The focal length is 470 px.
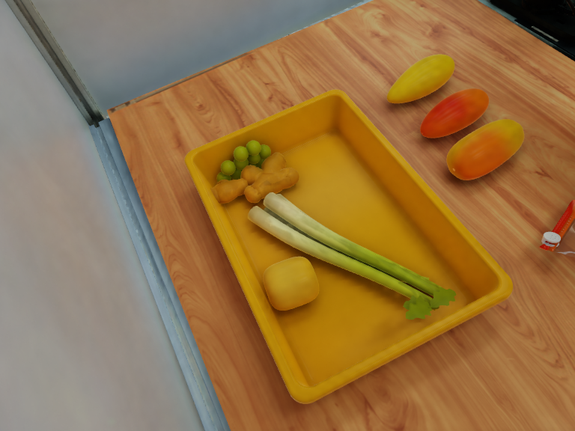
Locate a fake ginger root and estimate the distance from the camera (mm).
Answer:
(251, 185), 649 mm

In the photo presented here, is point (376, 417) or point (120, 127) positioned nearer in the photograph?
point (376, 417)

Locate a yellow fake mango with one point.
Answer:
[420, 78]

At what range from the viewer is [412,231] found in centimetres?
60.1

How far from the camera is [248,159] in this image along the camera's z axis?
675mm

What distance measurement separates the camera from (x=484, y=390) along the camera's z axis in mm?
481

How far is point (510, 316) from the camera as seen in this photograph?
20.51 inches

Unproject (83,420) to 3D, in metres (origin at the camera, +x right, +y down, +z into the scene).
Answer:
(-0.113, 0.113, 0.259)

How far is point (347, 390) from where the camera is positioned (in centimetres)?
50.1

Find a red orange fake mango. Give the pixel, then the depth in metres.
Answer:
(474, 103), 0.660 metres

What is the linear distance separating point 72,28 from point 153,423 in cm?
68.2

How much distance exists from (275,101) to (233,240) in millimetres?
311

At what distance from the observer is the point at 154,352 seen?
48.9 centimetres

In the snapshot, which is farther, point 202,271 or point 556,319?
point 202,271

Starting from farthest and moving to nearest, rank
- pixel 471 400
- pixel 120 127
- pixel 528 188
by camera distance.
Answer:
pixel 120 127 → pixel 528 188 → pixel 471 400

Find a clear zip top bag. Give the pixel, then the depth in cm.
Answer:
(564, 222), 53.8 cm

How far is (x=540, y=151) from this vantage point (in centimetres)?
64.8

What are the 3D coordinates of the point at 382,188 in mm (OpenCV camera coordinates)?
(131, -38, 647)

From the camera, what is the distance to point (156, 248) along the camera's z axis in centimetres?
67.4

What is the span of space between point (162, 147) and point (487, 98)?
507mm

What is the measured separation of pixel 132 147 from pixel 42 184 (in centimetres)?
38.7

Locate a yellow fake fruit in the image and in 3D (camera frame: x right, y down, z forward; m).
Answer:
(295, 292), at (0.009, 0.087, 0.527)
